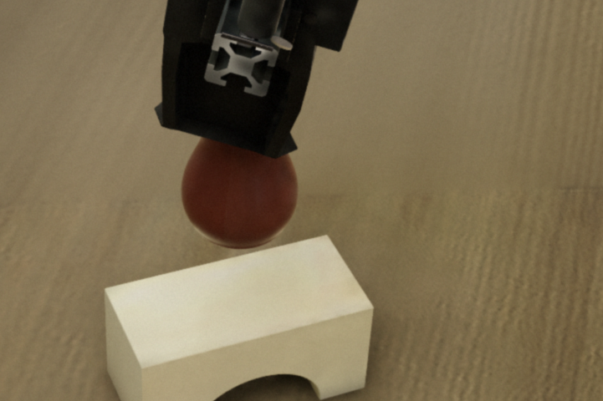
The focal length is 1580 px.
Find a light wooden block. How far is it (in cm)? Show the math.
Location: (167, 336)
Endpoints: (108, 373), (369, 300)
Size in pixels = √((369 - 108)² + (373 - 300)²) = 271 px
True size ≈ 6.9 cm
Depth = focal length × true size / size in pixels = 1580 × 6.9 / 271 = 40.2 cm
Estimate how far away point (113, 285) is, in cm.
43.6
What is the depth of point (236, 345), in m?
0.381
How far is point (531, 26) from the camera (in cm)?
55.0
